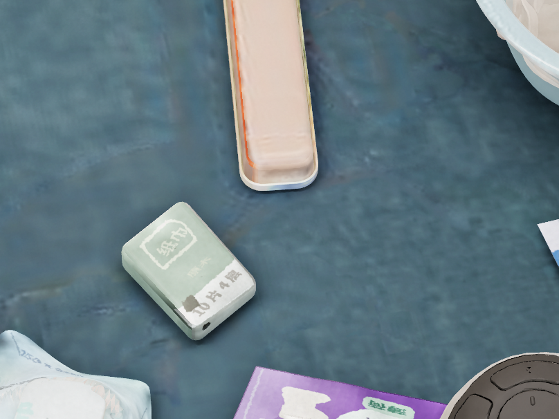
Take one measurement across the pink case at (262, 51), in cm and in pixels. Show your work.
Real span ≈ 4.5 cm
Edge pixels: (232, 55), (301, 48)
Span in the image = √((301 - 232)² + (55 - 48)²) = 69 px
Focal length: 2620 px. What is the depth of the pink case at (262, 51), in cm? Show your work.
Depth = focal length · real span / span in the image = 2620 · 4.5 / 69 = 170.9 cm
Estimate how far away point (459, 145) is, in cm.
168.1
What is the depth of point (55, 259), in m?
1.638
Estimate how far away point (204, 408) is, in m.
1.583
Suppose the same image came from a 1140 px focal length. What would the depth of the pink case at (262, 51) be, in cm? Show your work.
Depth = focal length · real span / span in the image = 1140 · 4.5 / 69 = 74.3 cm
